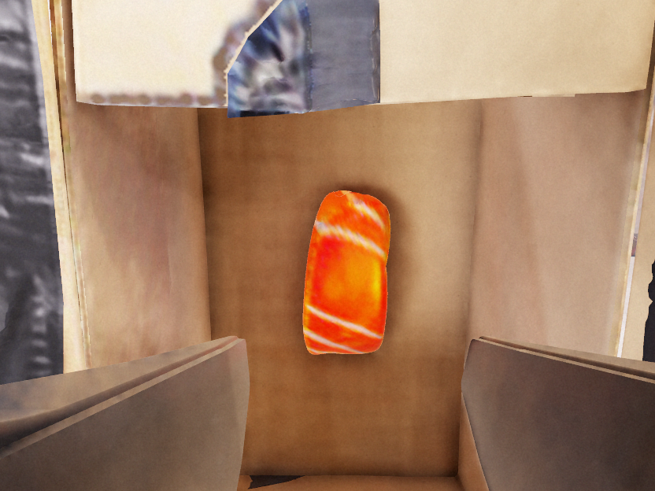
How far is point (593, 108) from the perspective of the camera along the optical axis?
4.96 inches

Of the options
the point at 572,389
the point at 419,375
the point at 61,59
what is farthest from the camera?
the point at 419,375

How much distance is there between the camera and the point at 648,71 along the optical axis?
0.350 ft

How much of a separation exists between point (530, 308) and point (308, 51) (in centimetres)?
9.9

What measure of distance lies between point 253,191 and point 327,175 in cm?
2.8

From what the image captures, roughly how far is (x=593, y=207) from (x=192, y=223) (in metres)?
0.125

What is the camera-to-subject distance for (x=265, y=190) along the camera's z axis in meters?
0.216

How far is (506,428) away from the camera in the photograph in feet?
0.248

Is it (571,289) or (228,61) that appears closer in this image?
(228,61)

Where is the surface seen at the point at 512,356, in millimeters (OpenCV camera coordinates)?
(23, 14, 73)

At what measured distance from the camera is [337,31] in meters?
0.101

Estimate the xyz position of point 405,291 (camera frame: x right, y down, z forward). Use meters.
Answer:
(0.030, 0.018, 0.227)

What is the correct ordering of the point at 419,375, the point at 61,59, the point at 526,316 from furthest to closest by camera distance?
the point at 419,375 → the point at 526,316 → the point at 61,59

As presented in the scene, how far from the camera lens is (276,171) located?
21.4cm

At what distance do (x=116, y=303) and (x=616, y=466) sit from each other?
107 millimetres

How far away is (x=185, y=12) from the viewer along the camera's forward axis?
3.96 inches

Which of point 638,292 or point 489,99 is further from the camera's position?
point 489,99

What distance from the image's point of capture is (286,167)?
21.4cm

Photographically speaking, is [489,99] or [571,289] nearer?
[571,289]

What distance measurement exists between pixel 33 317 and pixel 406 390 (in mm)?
162

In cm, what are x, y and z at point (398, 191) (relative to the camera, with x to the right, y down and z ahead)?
(2.7, -2.0, 21.7)

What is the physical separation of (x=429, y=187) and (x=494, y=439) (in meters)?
0.146

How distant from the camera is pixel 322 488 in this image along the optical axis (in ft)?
0.781
